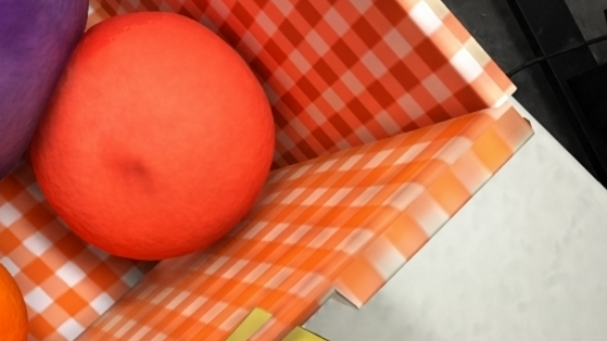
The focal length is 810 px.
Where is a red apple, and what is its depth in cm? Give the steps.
Location: (178, 144)
Opposite edges: (102, 250), (211, 31)
Apparent size = sqrt((211 - 102)^2 + (250 - 31)^2) = 245 px
Real size ≈ 5.4 cm
Depth = focal length * real size / apparent size = 810 * 5.4 / 245 = 17.9 cm
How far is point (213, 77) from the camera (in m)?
0.173
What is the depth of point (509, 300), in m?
0.242
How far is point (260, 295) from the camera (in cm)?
14.4
